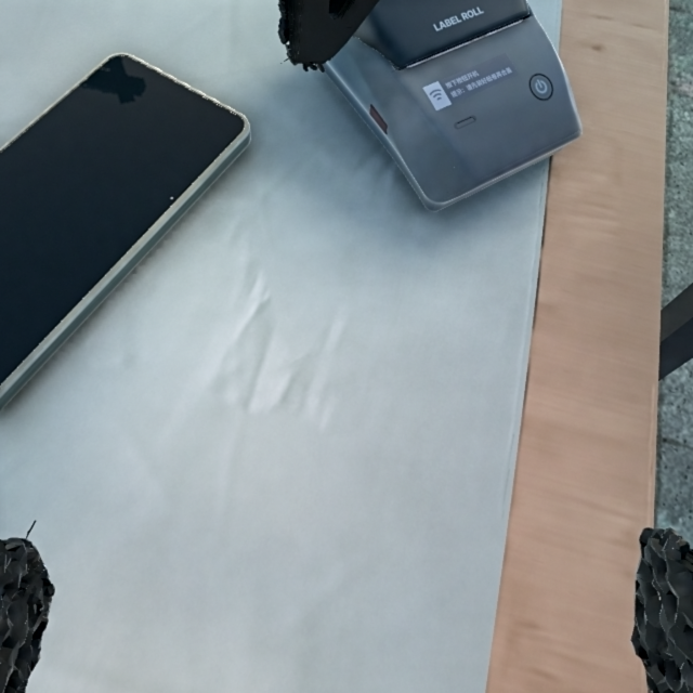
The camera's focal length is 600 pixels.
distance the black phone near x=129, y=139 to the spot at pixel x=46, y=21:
0.101m
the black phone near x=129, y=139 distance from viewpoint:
0.258m
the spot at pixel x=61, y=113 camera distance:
0.262m
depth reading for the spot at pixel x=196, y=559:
0.202m
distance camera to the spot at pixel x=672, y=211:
0.930m
